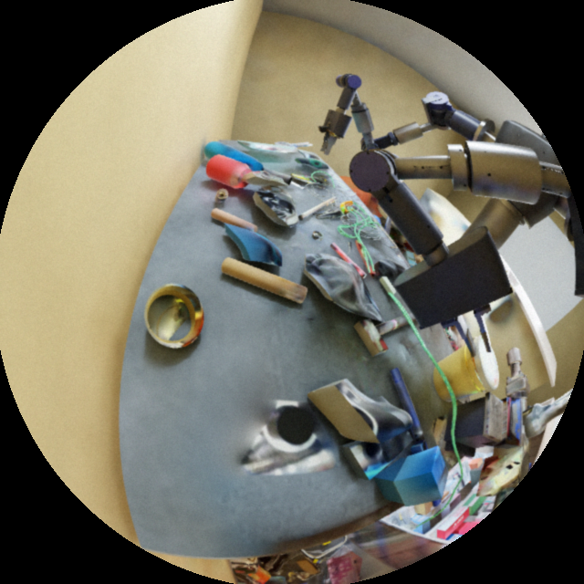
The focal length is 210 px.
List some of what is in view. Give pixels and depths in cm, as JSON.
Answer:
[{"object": "blue block", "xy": [416, 472], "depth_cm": 14.7}, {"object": "dark grey block", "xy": [477, 422], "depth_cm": 19.2}]

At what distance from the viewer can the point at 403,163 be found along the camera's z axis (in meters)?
0.200

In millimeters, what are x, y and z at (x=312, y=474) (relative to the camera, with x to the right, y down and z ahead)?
(26, 235, 189)

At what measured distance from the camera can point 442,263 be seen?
0.198m

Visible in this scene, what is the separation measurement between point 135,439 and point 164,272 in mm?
275

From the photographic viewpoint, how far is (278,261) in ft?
1.192

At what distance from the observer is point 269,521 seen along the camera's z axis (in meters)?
0.135

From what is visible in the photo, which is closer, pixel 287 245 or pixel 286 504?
pixel 286 504

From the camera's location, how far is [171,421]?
0.621 ft

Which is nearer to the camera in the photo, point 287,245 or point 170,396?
point 170,396

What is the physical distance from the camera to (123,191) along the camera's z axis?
0.234m

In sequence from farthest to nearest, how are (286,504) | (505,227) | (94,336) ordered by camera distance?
(505,227) → (94,336) → (286,504)

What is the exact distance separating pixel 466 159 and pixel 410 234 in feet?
0.418

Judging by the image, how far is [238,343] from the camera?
0.921 ft

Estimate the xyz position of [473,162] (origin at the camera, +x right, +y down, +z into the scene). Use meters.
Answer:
(0.197, -0.140, 0.128)

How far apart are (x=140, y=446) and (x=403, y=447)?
13.93 inches

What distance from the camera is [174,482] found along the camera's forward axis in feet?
0.460

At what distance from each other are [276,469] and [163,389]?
6.97 inches
